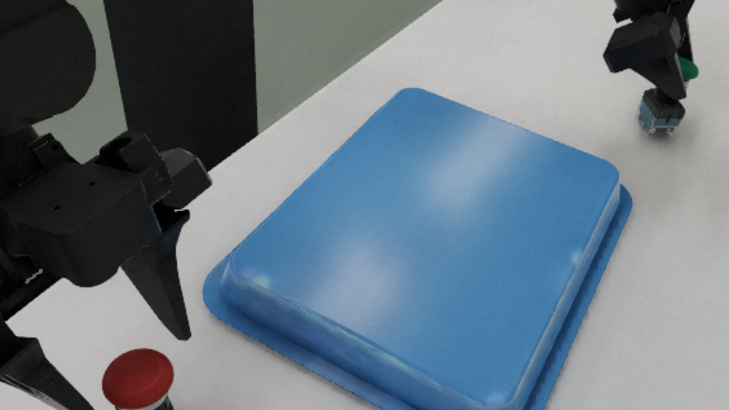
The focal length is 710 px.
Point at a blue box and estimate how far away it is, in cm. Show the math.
Pixel: (397, 225)
Edge pixels: (303, 182), (577, 330)
Apparent size = sqrt((577 - 303)^2 + (330 - 182)^2) = 311 px
Actual size: about 25.1 cm
Distance from the camera = focal length * actual size / apparent size = 710 * 25.1 / 311 = 57.3 cm
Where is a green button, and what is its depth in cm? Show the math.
Pixel: (670, 115)
Edge pixels: (638, 105), (678, 125)
Apparent size = sqrt((678 - 638)^2 + (125 - 105)^2) = 45 px
Actual size: about 4.7 cm
Distance from the camera = focal length * actual size / apparent size = 710 * 4.7 / 45 = 74.2 cm
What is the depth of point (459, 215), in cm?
58.5
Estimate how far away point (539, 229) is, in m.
0.58
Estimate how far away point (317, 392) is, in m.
0.49
